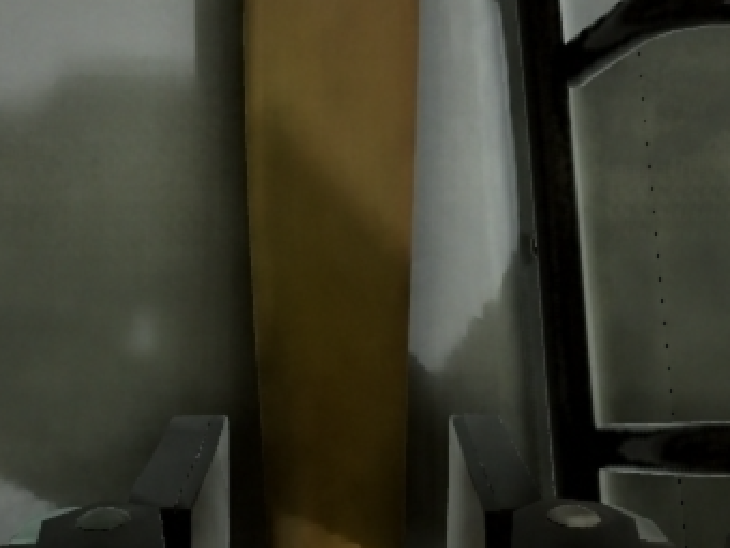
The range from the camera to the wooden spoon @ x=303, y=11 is 15cm.
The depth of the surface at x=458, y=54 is 17cm.
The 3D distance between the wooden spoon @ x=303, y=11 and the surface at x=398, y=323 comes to 4cm.
